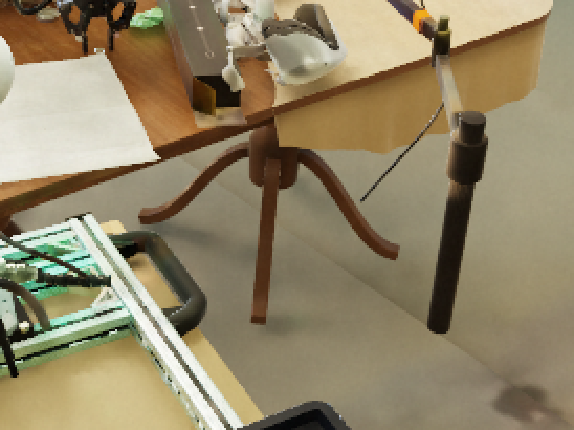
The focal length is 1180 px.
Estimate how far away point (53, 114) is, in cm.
196.9
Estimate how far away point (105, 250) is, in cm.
169.5
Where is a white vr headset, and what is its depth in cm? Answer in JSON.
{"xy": [306, 47], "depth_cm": 205.8}
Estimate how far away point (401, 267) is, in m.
3.034
